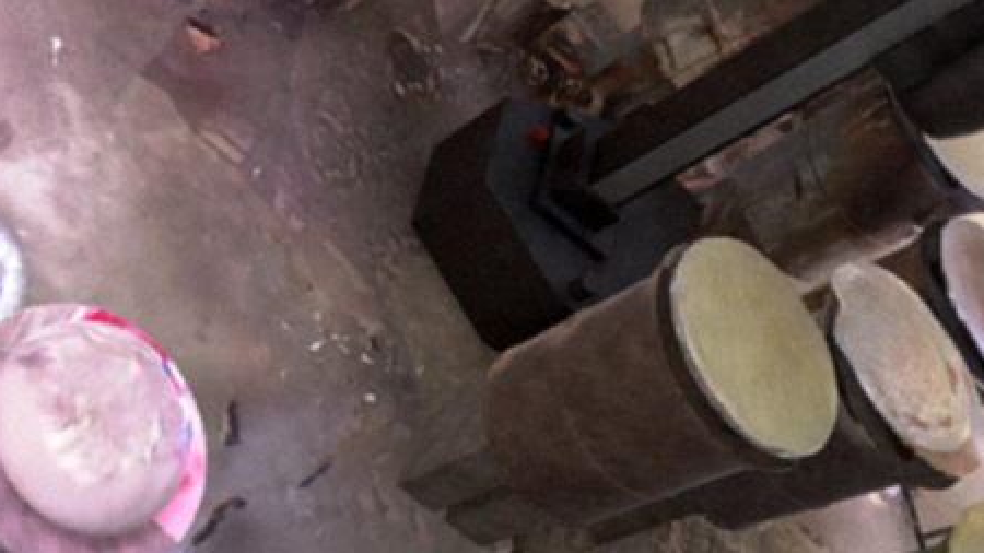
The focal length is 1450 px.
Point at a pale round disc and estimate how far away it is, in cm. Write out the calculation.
Pixel: (762, 374)
Edge pixels: (696, 244), (819, 450)
Apparent size = sqrt((819 - 696)**2 + (450 - 244)**2) = 240 px
Real size ~ 39.8 cm
Depth = focal length * real size / apparent size = 1450 * 39.8 / 240 = 240.5 cm
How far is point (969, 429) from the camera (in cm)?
274.4
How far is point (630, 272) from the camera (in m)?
3.214
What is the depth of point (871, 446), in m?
2.636
